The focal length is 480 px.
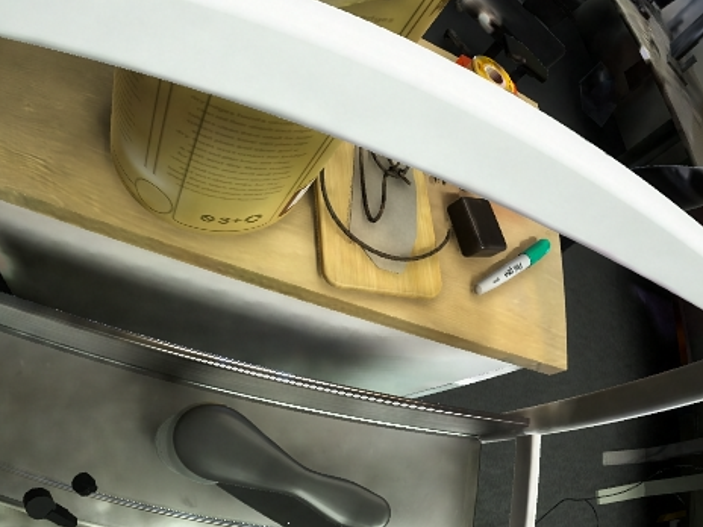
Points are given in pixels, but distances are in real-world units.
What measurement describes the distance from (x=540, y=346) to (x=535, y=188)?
42.6cm

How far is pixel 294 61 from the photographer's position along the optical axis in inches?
2.78

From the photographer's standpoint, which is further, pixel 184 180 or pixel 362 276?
pixel 362 276

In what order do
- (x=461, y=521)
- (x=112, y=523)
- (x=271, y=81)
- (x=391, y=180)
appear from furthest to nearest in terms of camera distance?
(x=391, y=180)
(x=461, y=521)
(x=112, y=523)
(x=271, y=81)

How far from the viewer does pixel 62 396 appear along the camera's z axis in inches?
10.66

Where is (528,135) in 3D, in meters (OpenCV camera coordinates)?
(0.033, -0.023, 0.082)

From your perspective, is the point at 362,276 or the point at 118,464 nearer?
the point at 118,464

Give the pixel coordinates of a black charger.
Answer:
[488, 236]

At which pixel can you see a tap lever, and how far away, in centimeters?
(209,442), 21.0 centimeters

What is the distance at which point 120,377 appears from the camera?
0.294 meters

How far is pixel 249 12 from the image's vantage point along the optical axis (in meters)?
0.063

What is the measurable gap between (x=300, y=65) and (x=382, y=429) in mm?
341

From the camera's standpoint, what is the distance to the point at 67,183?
12.47 inches

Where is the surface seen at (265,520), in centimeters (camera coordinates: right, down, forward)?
(-5.4, 18.1, 30.3)

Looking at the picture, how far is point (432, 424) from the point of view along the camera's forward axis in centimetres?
36.8

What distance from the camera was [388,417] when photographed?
35.1 centimetres

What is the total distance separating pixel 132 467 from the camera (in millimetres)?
276

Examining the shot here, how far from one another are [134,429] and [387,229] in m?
0.262

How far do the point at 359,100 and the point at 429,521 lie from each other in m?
0.373
